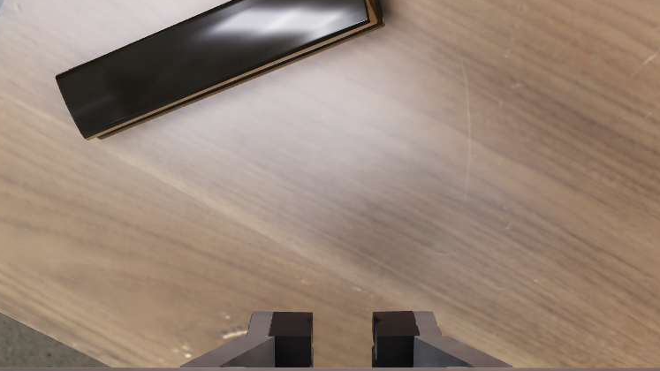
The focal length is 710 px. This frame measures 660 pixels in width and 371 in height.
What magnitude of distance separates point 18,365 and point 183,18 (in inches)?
46.96

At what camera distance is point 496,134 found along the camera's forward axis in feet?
1.192

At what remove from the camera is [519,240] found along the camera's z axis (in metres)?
0.376

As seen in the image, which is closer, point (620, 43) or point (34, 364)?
point (620, 43)

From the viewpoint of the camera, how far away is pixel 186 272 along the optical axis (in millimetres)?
381

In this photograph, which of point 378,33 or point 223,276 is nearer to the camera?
point 378,33

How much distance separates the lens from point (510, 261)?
14.89 inches

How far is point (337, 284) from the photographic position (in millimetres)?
382

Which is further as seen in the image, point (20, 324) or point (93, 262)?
point (20, 324)

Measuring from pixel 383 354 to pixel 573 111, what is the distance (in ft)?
0.800

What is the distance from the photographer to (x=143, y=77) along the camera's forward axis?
30.9cm

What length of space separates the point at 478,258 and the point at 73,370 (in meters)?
0.284

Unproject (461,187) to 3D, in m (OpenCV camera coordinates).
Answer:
(0.068, 0.001, 0.370)

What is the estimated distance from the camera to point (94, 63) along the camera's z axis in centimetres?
31.4

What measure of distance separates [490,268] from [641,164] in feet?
0.307

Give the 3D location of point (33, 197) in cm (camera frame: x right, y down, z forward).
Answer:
(-15.5, 0.6, 37.2)

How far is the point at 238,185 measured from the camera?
1.214 ft

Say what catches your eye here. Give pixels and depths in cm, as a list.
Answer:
- black stapler (244, 56): 30.0 cm
